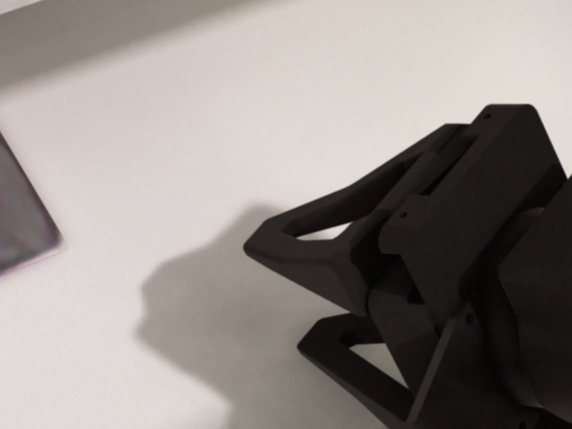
From the point at (469, 336), how far is the point at (539, 256) (centimetres)? Just the number. -> 3.6
What's the as-the-crow-flies distance from the point at (392, 276) to the point at (569, 227) (centimetres)? Just the number. -> 5.9
So how far away from us is the point at (430, 251) in this picture (centimetres)? Just the number. -> 60.7
Estimate depth: the point at (539, 256). Use centimetres. Just the number. -> 59.2
How far off is the point at (569, 227) from whoever took this picture (centimetres)? Just the number. -> 59.7
Depth of the point at (362, 324) minus depth of the point at (469, 336) (centimetres)? Just the number. -> 9.6
